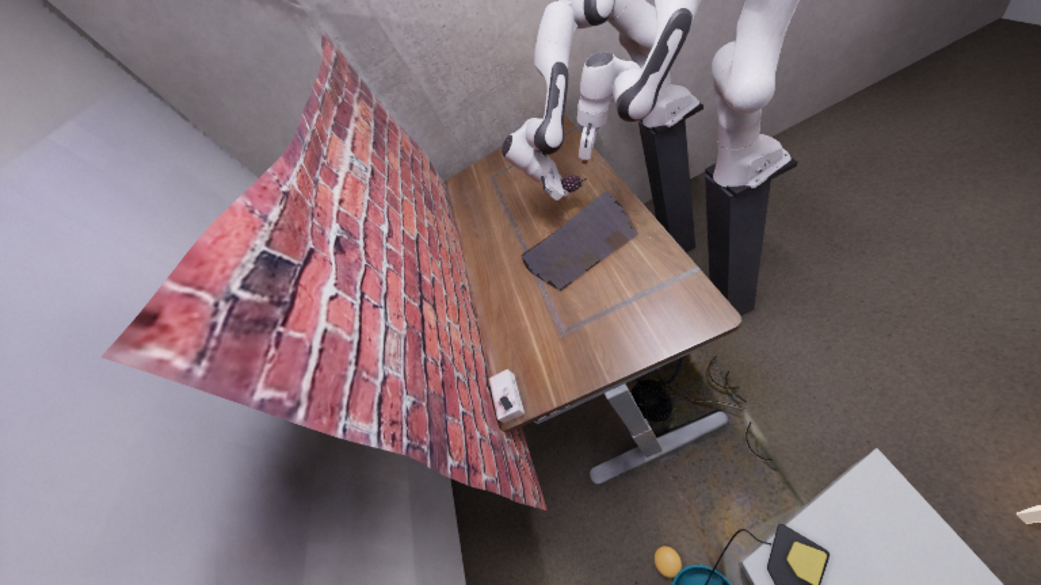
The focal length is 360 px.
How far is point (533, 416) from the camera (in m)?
1.068
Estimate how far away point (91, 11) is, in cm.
130.5
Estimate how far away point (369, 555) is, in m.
1.316
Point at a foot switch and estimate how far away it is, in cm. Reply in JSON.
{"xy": [801, 565], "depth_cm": 106.1}
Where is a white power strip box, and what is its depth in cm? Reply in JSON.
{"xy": [502, 390], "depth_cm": 110.4}
